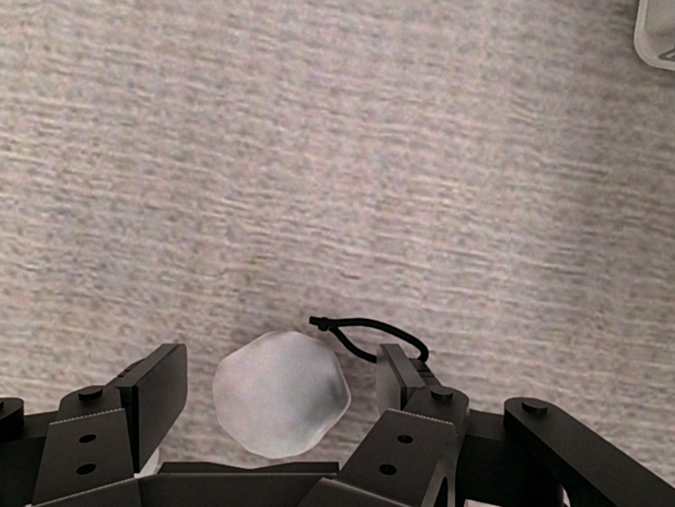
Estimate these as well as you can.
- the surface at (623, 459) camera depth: 0.075 metres
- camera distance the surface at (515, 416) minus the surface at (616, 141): -0.075 metres
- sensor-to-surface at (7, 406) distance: 0.087 metres
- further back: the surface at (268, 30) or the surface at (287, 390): the surface at (268, 30)
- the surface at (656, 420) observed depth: 0.177 metres
